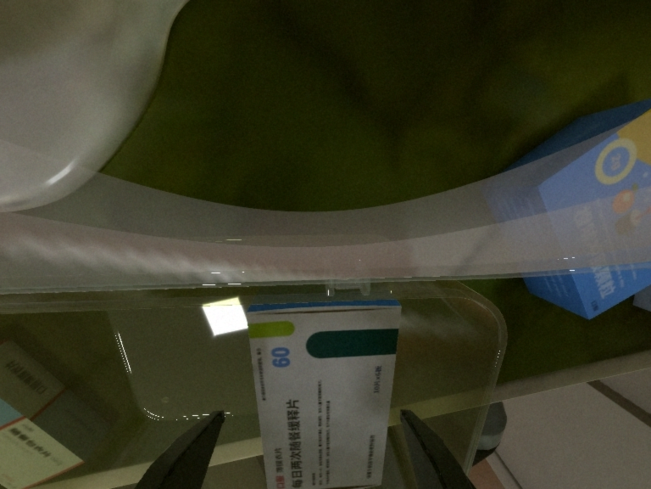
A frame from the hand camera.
estimated depth of the spot at pixel (533,312):
17.6 cm
the spot at pixel (159,55) depth from viewpoint:
10.7 cm
the spot at pixel (344,463) camera depth:
11.4 cm
the spot at pixel (289,126) range from camera:
12.4 cm
the spot at pixel (614,95) depth beyond the spot at pixel (65,101):
3.0 cm
the spot at pixel (141,143) range from camera:
12.1 cm
range the spot at pixel (344,463) to the spot at pixel (141,143):
22.6 cm
d(the spot at pixel (159,55), the spot at pixel (289,126)):
7.5 cm
